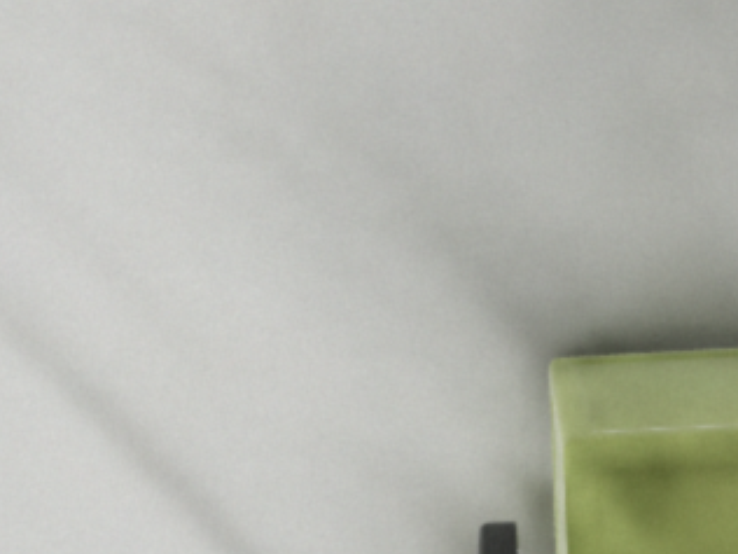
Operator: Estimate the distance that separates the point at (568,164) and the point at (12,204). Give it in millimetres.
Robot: Approximately 121 mm.
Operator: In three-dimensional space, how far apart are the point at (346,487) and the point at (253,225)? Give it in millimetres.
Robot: Approximately 65 mm.
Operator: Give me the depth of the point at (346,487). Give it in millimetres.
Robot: Approximately 203 mm.
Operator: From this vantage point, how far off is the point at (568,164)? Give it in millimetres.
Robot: Approximately 181 mm.
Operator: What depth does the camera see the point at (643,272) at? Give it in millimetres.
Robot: Approximately 183 mm.
